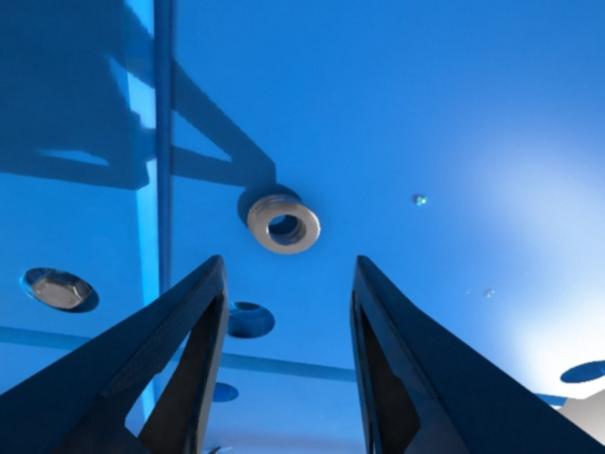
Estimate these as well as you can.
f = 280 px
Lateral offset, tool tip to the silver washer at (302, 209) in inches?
0.2 in to the right
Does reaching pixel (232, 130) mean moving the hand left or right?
Left
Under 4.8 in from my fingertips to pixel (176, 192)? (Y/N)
Y
